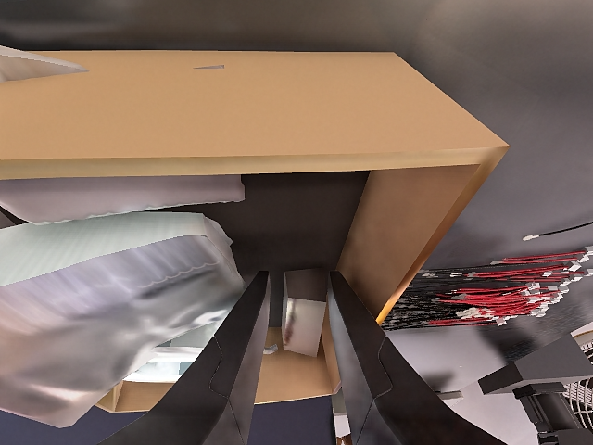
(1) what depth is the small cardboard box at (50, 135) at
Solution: around 39mm
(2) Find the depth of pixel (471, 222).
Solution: around 137mm
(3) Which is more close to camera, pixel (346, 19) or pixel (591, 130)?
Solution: pixel (346, 19)
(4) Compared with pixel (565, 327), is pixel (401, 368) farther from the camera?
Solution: no
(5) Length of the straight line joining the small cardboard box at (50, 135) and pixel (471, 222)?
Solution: around 156mm
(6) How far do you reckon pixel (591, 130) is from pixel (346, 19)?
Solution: around 101mm
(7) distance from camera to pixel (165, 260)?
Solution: around 79mm
